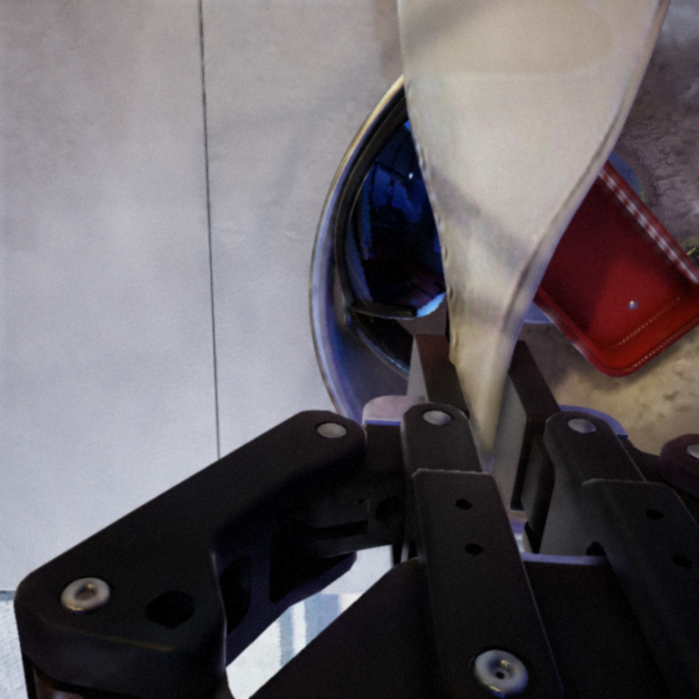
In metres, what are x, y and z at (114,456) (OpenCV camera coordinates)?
(-0.111, 0.050, 0.349)

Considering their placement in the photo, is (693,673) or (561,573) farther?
(561,573)

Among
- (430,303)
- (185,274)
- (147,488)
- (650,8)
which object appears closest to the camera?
(650,8)

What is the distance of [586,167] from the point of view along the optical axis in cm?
13.5

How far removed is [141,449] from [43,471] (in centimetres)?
4.9

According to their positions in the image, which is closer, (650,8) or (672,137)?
(650,8)

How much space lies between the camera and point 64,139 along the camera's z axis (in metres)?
0.288

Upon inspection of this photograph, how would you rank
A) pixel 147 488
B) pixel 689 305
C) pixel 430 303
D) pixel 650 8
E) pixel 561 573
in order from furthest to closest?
pixel 147 488
pixel 689 305
pixel 430 303
pixel 650 8
pixel 561 573

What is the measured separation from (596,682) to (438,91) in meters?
0.097

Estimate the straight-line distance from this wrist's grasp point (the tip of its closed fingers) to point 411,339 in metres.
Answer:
0.076

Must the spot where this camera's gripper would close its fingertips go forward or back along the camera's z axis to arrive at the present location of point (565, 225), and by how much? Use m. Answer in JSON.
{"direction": "back", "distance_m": 0.032}

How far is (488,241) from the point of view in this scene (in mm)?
140

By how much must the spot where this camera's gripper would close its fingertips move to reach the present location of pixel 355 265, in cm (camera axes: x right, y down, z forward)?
(-2.5, -3.2, 5.5)

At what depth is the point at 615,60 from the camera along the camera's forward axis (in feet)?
0.422

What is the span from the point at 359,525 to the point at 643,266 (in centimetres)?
20.0

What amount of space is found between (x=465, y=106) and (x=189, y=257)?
19.7 centimetres

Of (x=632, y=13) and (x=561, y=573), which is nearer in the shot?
(x=561, y=573)

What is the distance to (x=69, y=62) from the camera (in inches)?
10.88

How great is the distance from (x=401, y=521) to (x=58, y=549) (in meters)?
0.299

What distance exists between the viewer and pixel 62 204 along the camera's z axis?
29.8cm

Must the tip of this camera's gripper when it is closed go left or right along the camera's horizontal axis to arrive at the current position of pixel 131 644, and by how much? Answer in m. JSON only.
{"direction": "left", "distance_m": 0.049}

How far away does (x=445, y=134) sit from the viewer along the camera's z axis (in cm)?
13.4

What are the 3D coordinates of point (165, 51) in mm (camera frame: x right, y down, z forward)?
(-69, -111, 276)

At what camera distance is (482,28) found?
0.129 meters

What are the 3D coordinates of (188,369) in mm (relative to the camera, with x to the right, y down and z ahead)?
(-72, 9, 331)

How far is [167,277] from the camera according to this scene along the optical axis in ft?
1.025

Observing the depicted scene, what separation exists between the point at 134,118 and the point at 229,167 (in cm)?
4.0
